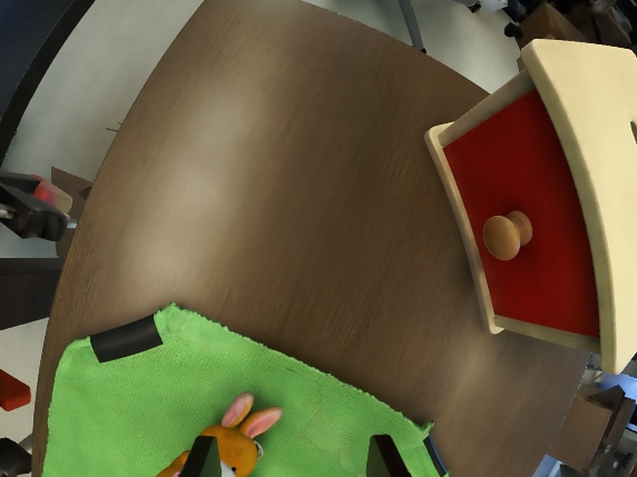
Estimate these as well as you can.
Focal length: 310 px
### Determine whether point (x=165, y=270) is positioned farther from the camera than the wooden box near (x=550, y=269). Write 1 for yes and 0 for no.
1

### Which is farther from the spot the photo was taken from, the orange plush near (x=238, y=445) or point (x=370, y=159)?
point (x=370, y=159)

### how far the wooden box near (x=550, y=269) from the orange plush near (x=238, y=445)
183 mm

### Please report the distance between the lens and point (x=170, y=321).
156 mm

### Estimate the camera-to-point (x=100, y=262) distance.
158 mm

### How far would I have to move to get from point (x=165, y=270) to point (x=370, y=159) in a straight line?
139 mm

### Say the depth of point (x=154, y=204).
166 mm

